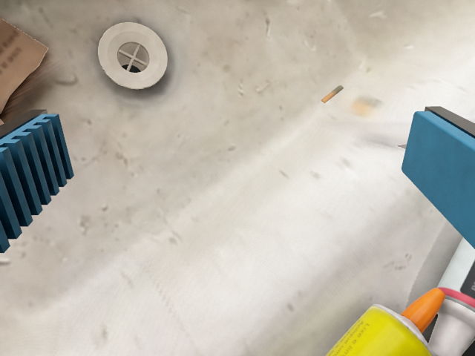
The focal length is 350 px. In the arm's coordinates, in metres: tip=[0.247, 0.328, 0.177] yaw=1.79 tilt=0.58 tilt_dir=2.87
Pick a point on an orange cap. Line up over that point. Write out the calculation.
Orange cap: at (430, 309)
Going straight down, the gripper lands at: (163, 174)
Gap right in the image ≈ 0.115 m
Gap up in the image ≈ -0.072 m
Image right, in the arm's axes = (cos(yaw), sin(yaw)) = (cos(1.79), sin(1.79)) = (-0.217, 0.976)
Image up, in the arm's axes = (-sin(yaw), cos(yaw)) = (-0.976, -0.217)
Move = gap right × image right + gap up × image up = 0.115 × (-0.217, 0.976) + (-0.072) × (-0.976, -0.217) = (0.045, 0.128) m
Target = tip + move = (0.247, 0.328) + (0.045, 0.128) = (0.292, 0.456) m
Distance to move = √(0.045² + 0.128²) = 0.136 m
Lined up before moving (within 0.02 m)? 0.136 ≥ 0.02, so no
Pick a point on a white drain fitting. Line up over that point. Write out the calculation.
White drain fitting: at (139, 41)
Going straight down, the gripper lands at: (163, 174)
Gap right in the image ≈ -0.018 m
Gap up in the image ≈ 0.102 m
Image right, in the arm's axes = (cos(yaw), sin(yaw)) = (cos(1.79), sin(1.79)) = (-0.217, 0.976)
Image up, in the arm's axes = (-sin(yaw), cos(yaw)) = (-0.976, -0.217)
Move = gap right × image right + gap up × image up = -0.018 × (-0.217, 0.976) + 0.102 × (-0.976, -0.217) = (-0.096, -0.040) m
Target = tip + move = (0.247, 0.328) + (-0.096, -0.040) = (0.151, 0.288) m
Distance to move = √((-0.096)² + (-0.040)²) = 0.104 m
Lined up before moving (within 0.02 m)? 0.104 ≥ 0.02, so no
